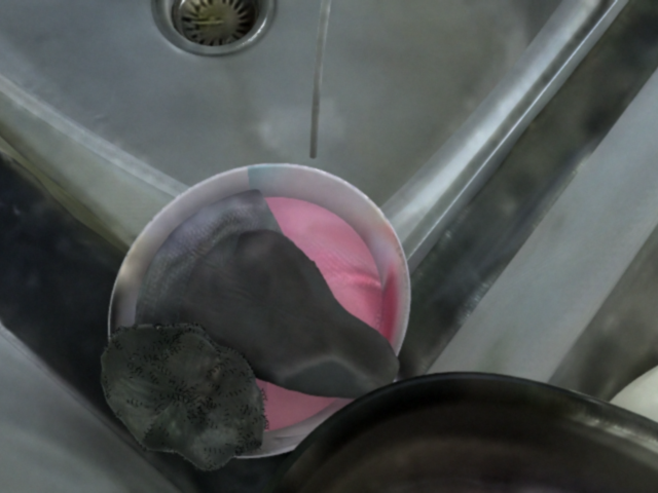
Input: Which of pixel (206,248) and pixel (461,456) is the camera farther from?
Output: pixel (206,248)
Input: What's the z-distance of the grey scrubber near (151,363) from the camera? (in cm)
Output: 21.5 cm
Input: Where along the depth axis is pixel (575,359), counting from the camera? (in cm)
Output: 15.0 cm
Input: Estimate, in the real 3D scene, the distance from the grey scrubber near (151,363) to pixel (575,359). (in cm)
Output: 14.2 cm
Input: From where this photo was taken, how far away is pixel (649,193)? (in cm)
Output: 18.7 cm
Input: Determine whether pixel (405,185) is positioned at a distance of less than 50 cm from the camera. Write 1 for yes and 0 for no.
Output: 1
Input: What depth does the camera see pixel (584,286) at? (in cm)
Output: 17.8 cm
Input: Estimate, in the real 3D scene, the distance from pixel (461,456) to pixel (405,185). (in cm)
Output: 22.7 cm
